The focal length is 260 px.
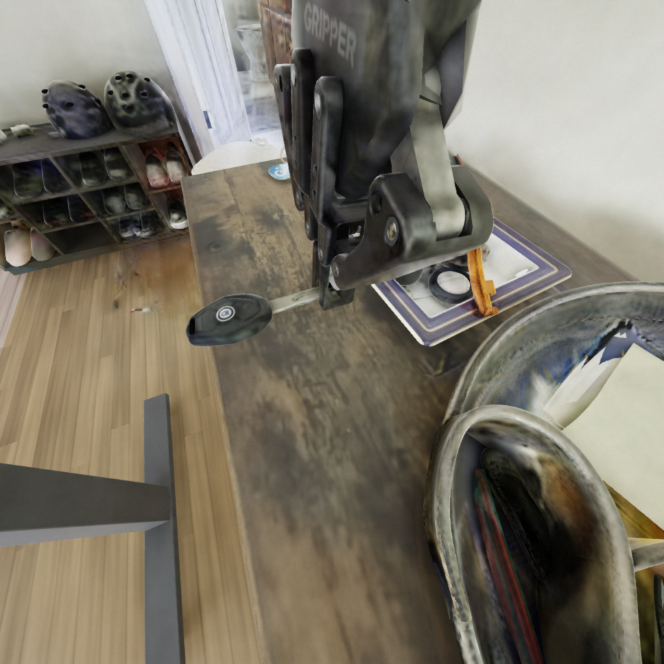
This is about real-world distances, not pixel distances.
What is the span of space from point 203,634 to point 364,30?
1.02m

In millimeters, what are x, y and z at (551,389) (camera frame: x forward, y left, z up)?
(162, -134, -35)

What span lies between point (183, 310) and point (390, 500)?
4.155 ft

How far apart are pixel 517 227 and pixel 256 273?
0.883 ft

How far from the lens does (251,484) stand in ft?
0.48

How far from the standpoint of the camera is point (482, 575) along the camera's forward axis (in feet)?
0.37

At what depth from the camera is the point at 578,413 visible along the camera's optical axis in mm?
154

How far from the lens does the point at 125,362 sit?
104.1 cm

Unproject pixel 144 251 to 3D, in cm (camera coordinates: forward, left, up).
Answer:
(141.0, 100.1, 42.7)

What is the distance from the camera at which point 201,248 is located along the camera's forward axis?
0.856 ft

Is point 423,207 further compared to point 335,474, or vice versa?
point 335,474

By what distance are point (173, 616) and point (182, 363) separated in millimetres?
718

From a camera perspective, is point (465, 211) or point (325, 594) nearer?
point (465, 211)

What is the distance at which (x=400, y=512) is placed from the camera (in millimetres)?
140

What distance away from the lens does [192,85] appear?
1288 mm

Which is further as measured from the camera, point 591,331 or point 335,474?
point 591,331

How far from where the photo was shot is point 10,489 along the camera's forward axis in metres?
0.37
